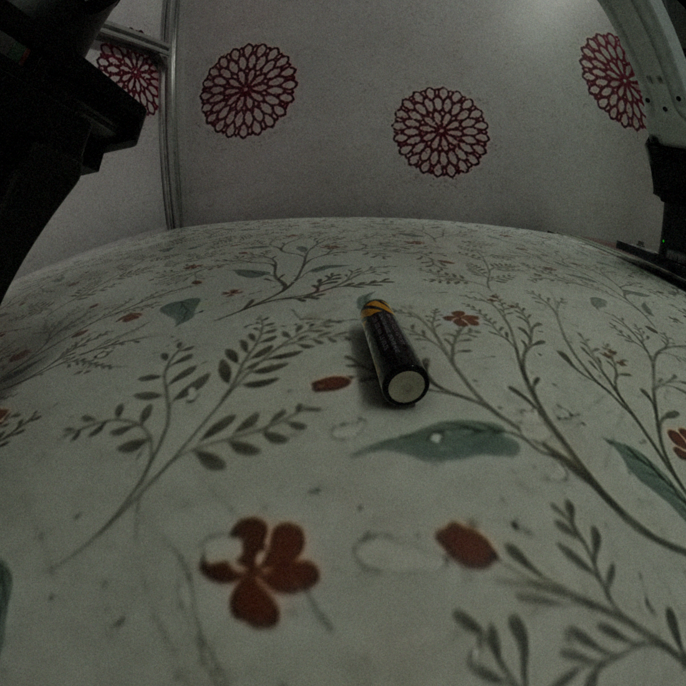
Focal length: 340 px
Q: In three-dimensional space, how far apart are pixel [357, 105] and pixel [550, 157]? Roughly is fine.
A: around 36 cm
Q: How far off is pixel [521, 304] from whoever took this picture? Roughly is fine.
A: around 13 cm
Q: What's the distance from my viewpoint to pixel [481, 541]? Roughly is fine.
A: around 4 cm
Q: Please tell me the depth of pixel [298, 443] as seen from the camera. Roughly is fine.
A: around 6 cm
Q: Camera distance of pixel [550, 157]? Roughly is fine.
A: around 47 cm
